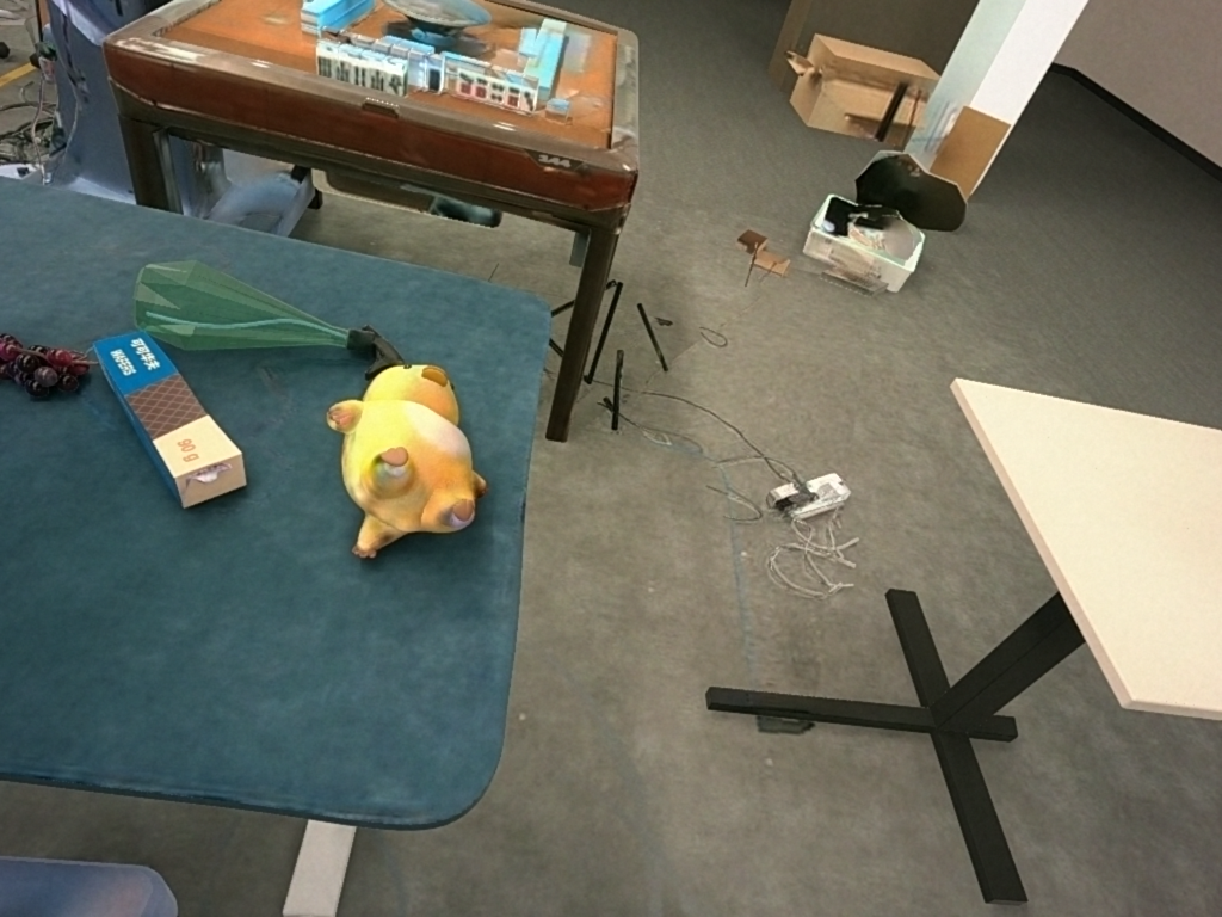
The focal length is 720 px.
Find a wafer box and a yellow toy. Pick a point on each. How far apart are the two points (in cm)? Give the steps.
Wafer box: at (179, 447), depth ≈ 63.5 cm
Yellow toy: at (397, 484), depth ≈ 58.0 cm
Difference in the image plane ≈ 20.9 cm
Depth difference = 63.5 - 58.0 = 5.5 cm
Straight-line distance = √(difference in the image plane² + depth difference²) = √(20.9² + 5.5²) = 21.6 cm
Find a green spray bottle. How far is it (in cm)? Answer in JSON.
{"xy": [167, 297], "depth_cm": 72.9}
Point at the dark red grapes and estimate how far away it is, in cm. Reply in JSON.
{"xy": [42, 359], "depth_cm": 69.3}
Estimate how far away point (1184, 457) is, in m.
1.242
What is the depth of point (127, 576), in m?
0.585
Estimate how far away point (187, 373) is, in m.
0.757
